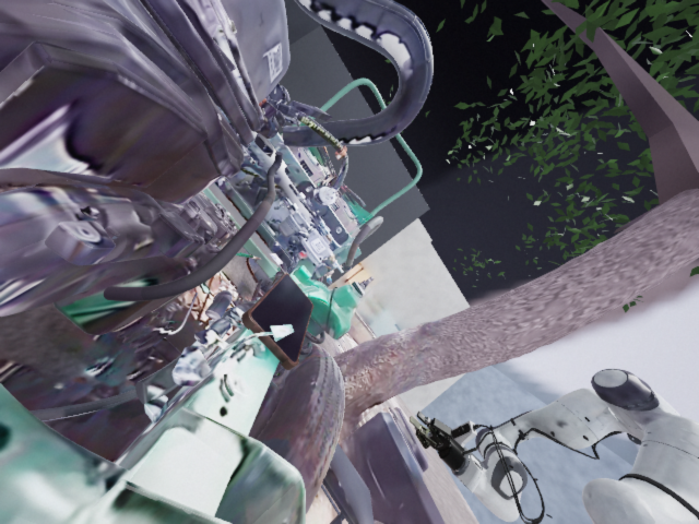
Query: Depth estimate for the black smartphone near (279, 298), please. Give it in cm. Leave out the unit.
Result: 27
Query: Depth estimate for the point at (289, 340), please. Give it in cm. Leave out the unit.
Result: 23
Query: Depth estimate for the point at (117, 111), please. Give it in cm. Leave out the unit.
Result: 12
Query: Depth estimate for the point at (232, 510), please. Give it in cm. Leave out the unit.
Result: 13
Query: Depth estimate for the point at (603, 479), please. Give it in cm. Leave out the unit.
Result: 40
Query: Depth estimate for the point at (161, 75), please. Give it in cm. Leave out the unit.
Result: 12
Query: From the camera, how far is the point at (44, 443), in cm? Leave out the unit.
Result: 8
